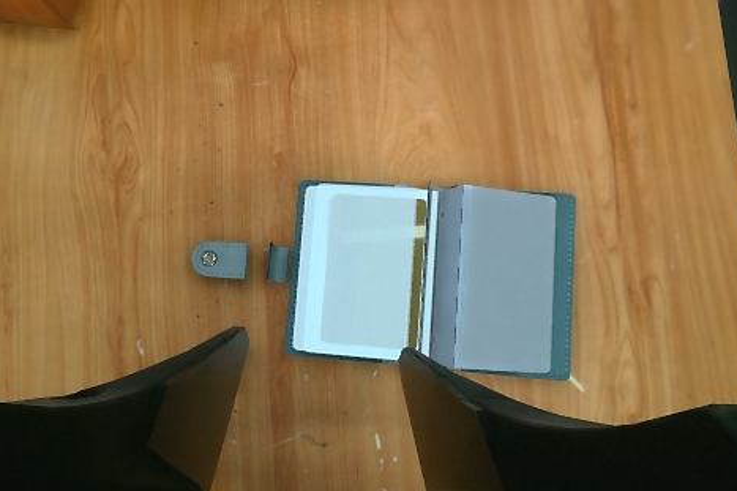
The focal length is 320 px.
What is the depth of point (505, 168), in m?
0.19
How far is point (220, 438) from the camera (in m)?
0.12
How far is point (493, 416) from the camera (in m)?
0.07
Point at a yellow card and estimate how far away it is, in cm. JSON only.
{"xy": [417, 248], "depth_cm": 17.9}
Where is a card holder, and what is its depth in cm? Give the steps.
Location: (521, 307)
Endpoints: (292, 262), (572, 288)
Size in pixels = √((572 - 292)² + (288 - 262)²) = 281 px
Actual size ≈ 15.6 cm
Depth = focal length × actual size / size in pixels = 320 × 15.6 / 281 = 17.8 cm
